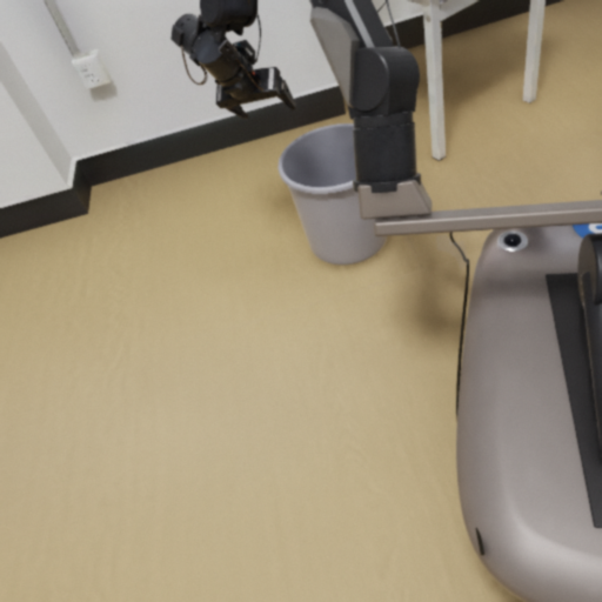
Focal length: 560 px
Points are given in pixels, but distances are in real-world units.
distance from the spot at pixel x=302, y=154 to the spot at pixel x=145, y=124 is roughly 0.625 m
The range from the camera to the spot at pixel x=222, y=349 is 1.175 m.
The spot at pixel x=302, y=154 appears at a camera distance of 1.235 m.
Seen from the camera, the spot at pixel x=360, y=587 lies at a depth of 0.819 m.
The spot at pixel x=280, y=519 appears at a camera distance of 0.911 m.
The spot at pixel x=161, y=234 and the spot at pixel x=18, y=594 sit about 0.874 m from each other.
